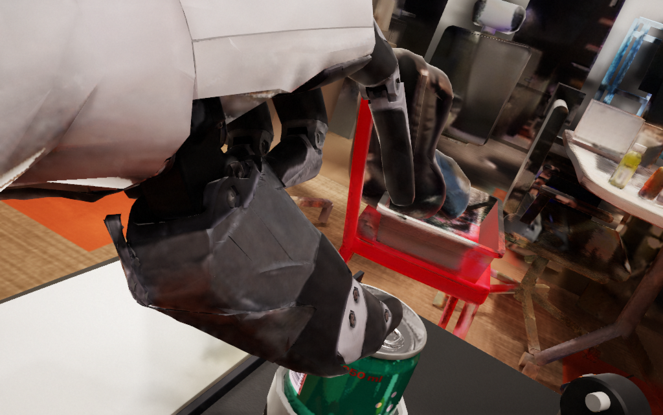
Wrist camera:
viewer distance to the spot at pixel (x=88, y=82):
72 millimeters.
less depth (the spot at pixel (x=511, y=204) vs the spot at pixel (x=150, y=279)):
The spot at pixel (x=150, y=279).
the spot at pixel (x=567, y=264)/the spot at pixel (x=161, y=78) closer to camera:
The spot at pixel (x=161, y=78).
